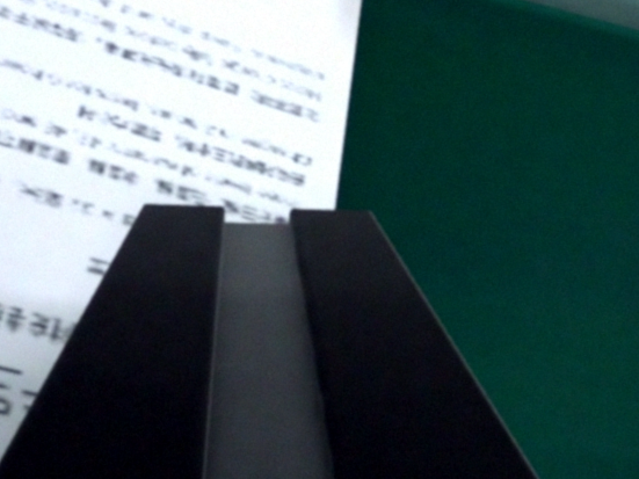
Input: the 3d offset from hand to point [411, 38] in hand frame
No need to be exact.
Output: Travel 2 inches to the right, 1 inch up and 6 inches forward.
